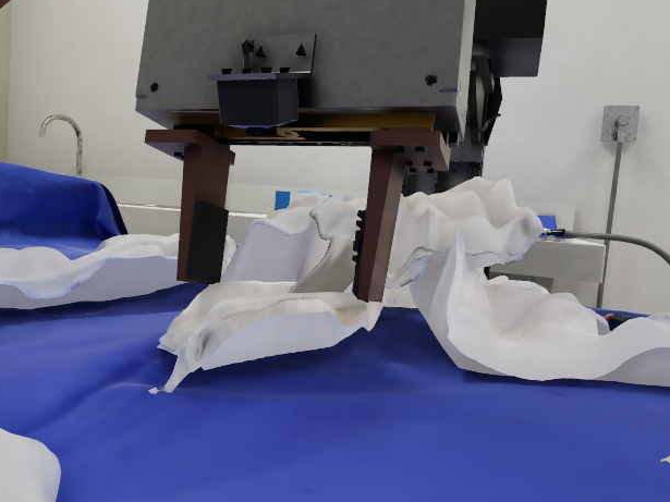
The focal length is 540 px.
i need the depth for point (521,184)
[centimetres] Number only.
168
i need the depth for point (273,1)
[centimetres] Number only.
23
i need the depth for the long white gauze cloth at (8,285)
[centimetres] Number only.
25
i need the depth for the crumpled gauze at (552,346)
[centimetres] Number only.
25
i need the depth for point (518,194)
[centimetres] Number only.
168
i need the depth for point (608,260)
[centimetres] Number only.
161
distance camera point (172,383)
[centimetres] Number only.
17
